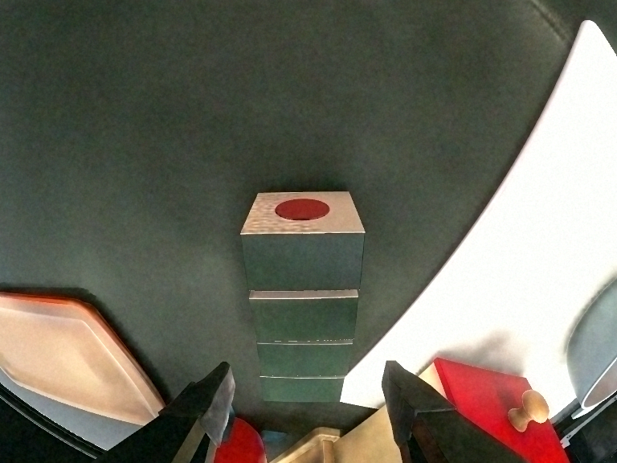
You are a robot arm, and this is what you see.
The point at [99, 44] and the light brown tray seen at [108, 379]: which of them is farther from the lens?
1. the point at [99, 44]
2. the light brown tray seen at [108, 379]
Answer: 2
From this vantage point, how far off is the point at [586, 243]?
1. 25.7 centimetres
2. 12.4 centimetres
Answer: 2
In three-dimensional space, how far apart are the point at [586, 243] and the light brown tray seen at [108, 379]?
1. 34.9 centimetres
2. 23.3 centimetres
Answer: 1
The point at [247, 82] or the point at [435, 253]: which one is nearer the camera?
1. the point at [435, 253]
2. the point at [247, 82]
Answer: 2
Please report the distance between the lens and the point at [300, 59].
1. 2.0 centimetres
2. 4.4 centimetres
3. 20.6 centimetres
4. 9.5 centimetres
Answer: 4
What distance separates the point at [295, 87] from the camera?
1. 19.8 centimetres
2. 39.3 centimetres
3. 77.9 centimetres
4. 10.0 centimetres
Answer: 4
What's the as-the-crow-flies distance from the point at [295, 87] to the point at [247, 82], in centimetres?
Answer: 1.8 centimetres
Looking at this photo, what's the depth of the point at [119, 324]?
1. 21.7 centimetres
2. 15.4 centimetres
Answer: 2
